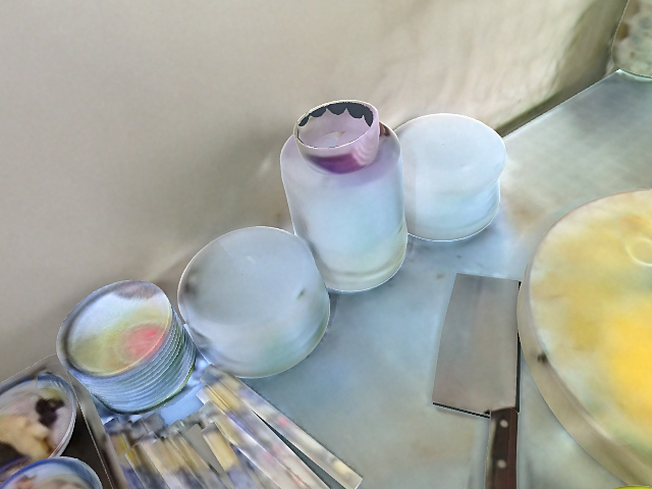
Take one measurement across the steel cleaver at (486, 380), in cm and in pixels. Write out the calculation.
Actual span ~ 9.5 cm
Edges: (435, 379), (519, 382)
Span in pixels = sqrt((519 - 435)**2 + (382 - 379)**2) = 84 px
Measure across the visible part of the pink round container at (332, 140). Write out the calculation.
Actual span ~ 9.5 cm
Edges: (299, 152), (380, 123)
Span in pixels = sqrt((380 - 299)**2 + (152 - 123)**2) = 86 px
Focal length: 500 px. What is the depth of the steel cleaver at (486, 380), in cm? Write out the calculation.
Depth = focal length * actual span / span in pixels = 500 * 9.5 / 84 = 56.5 cm
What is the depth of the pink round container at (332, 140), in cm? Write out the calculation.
Depth = focal length * actual span / span in pixels = 500 * 9.5 / 86 = 55.2 cm
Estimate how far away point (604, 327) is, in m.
0.557
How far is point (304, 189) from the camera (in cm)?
57.1
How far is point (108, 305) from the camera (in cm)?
58.6
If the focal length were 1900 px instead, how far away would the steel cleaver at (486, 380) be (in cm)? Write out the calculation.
Depth = focal length * actual span / span in pixels = 1900 * 9.5 / 84 = 214.9 cm
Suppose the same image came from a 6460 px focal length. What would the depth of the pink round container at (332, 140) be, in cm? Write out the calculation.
Depth = focal length * actual span / span in pixels = 6460 * 9.5 / 86 = 713.6 cm
